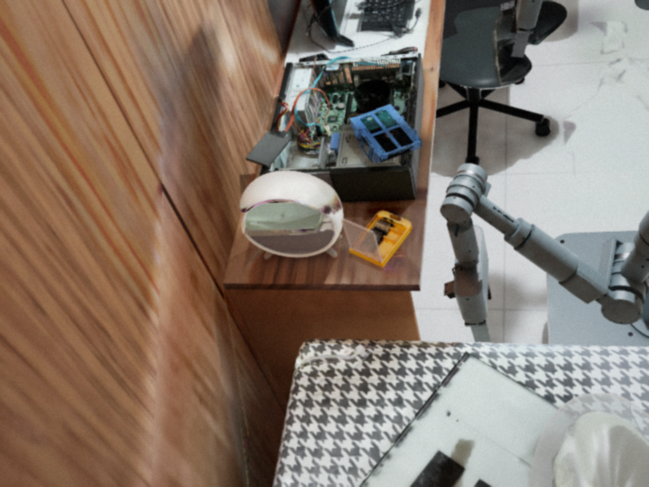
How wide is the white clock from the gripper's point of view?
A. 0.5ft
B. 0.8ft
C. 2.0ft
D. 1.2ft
B
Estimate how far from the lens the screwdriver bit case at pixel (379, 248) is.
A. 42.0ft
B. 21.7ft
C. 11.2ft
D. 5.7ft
D
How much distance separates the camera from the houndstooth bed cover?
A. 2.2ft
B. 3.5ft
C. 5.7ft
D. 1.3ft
C
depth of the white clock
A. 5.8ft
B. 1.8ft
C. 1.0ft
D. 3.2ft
A
